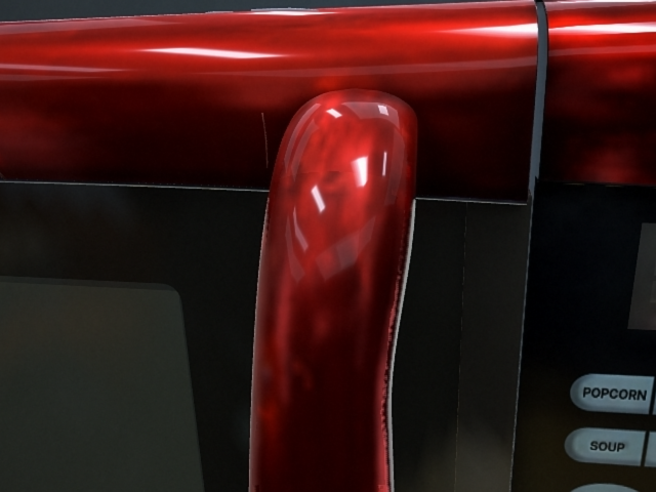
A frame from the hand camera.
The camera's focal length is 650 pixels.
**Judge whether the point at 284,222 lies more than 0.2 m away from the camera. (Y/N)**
N.

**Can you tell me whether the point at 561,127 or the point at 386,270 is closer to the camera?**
point at 386,270

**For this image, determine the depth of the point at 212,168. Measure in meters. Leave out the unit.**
0.121

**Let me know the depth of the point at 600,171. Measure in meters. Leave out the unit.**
0.125

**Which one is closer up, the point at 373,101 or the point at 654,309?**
point at 373,101

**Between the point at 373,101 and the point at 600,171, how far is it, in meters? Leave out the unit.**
0.049

